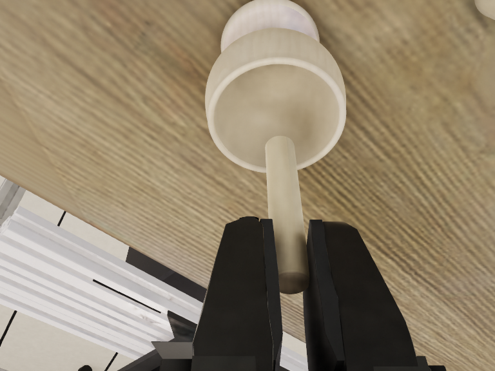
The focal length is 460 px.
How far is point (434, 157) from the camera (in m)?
0.23
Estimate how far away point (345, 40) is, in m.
0.19
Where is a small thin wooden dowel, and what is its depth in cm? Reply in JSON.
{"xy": [283, 208], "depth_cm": 11.5}
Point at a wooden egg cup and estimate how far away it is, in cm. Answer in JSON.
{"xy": [262, 98], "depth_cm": 17.8}
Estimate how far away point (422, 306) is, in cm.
32.7
